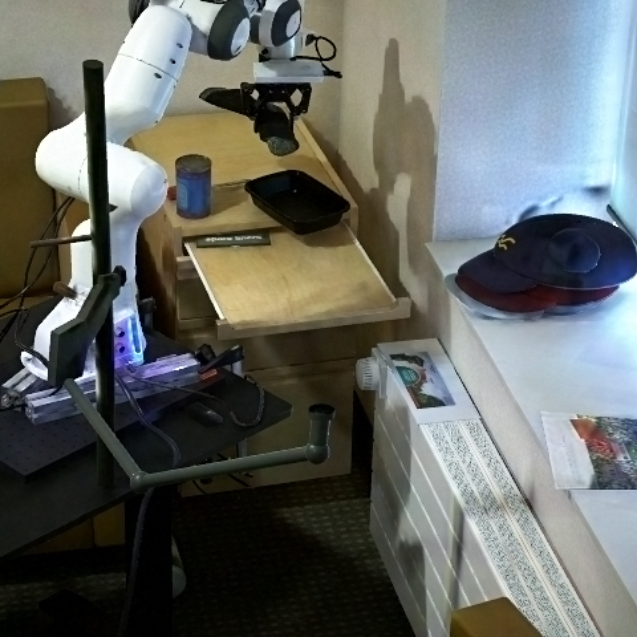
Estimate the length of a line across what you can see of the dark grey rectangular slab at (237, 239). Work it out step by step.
Physical size ≈ 15.5 cm
Edges: (195, 241), (270, 238)
Size in the image = √((270 - 195)² + (241 - 238)²) = 75 px
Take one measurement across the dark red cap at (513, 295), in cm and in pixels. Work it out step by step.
Physical size ≈ 24.8 cm
Edges: (464, 292), (598, 301)
Size in the image = √((598 - 464)² + (301 - 292)²) = 134 px
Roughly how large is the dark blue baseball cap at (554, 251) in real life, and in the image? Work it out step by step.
Physical size ≈ 28.7 cm
Edges: (480, 254), (635, 249)
Size in the image = √((635 - 480)² + (254 - 249)²) = 155 px
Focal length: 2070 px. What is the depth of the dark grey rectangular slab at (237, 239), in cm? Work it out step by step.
Depth = focal length · physical size / size in the image = 2070 · 15.5 / 75 = 427.8 cm
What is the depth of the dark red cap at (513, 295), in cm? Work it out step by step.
Depth = focal length · physical size / size in the image = 2070 · 24.8 / 134 = 383.1 cm
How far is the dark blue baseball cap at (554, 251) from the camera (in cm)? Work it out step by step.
Depth = focal length · physical size / size in the image = 2070 · 28.7 / 155 = 383.3 cm
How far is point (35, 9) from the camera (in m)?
4.513
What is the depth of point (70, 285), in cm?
356.1
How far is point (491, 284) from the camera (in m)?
3.821
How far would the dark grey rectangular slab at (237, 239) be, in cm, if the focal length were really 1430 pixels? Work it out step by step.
Depth = focal length · physical size / size in the image = 1430 · 15.5 / 75 = 295.5 cm
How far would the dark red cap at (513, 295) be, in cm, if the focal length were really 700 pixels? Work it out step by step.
Depth = focal length · physical size / size in the image = 700 · 24.8 / 134 = 129.6 cm
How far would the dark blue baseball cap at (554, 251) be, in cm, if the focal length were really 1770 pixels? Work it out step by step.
Depth = focal length · physical size / size in the image = 1770 · 28.7 / 155 = 327.7 cm
